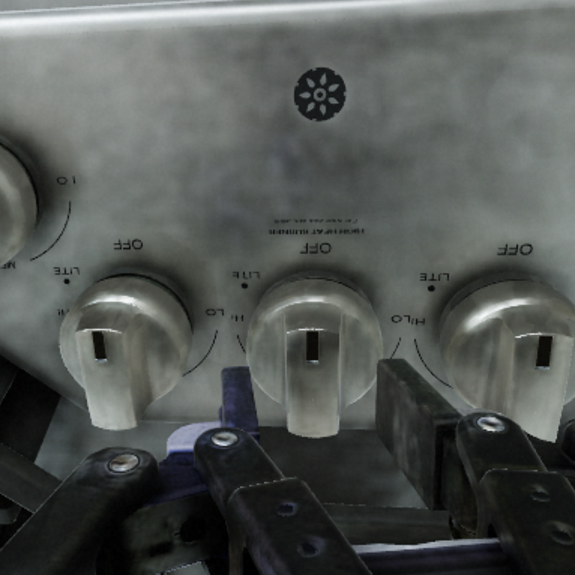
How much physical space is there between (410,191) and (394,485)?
0.16 meters

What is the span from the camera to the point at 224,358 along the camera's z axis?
0.23 meters

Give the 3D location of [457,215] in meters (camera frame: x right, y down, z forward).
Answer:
(0.052, -0.022, 0.205)

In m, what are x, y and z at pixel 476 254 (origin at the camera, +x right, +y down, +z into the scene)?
(0.059, -0.011, 0.211)

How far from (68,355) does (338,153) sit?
10.8 centimetres

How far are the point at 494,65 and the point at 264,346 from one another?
0.342 feet

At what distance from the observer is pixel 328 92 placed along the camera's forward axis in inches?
7.46

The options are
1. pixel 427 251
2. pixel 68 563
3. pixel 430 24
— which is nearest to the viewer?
pixel 68 563

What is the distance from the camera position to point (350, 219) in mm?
206

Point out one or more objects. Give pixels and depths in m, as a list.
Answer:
- stove knob (322, 329): 0.181 m

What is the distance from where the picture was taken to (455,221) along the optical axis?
20.6 cm

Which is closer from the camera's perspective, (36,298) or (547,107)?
(547,107)

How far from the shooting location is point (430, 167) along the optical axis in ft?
0.65

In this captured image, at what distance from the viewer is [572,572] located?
8.3 cm

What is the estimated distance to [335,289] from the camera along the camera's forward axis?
0.20 metres

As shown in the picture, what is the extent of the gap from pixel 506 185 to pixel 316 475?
0.546ft

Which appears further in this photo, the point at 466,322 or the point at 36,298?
the point at 36,298

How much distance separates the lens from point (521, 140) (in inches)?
7.69
